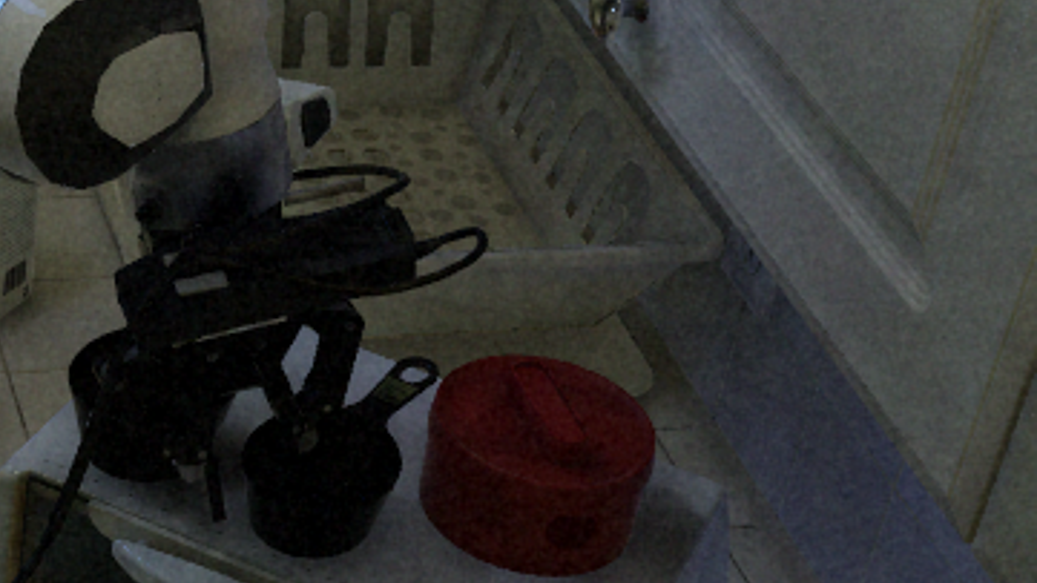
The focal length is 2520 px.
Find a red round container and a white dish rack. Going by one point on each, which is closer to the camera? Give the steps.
Red round container: at (558, 475), depth ~ 130.7 cm
White dish rack: at (527, 291), depth ~ 178.8 cm
Depths: 130.7 < 178.8
Answer: red round container
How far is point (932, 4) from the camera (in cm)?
93.2
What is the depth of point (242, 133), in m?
1.170
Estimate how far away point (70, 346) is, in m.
1.792
